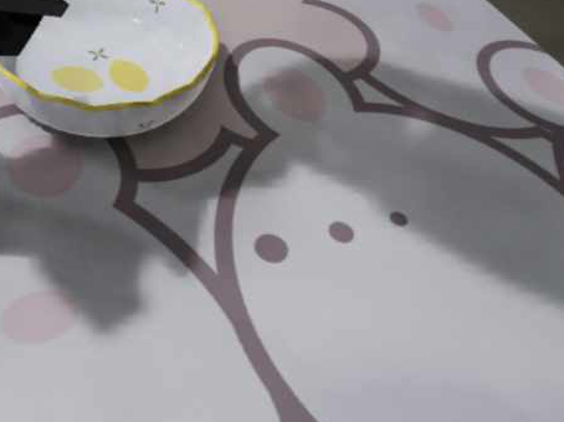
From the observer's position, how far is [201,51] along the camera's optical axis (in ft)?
1.376

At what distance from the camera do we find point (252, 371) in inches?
12.36

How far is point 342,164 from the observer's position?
41.1 centimetres

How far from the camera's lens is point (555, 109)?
0.495 meters

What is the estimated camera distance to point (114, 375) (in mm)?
296

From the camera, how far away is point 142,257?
13.22 inches

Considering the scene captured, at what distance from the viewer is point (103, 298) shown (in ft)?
1.038

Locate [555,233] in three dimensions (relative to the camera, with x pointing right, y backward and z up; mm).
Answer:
(156, -416, -10)

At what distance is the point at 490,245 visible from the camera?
39.8 cm

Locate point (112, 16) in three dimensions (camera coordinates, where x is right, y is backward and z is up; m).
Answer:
(-0.120, -0.441, 0.138)

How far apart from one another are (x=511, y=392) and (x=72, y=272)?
0.705 feet

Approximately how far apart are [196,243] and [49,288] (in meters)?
0.079

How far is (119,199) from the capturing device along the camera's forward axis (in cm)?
35.5

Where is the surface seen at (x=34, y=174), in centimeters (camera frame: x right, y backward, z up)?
(-13.8, -35.1, 2.0)

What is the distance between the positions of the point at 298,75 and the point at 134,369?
242 mm
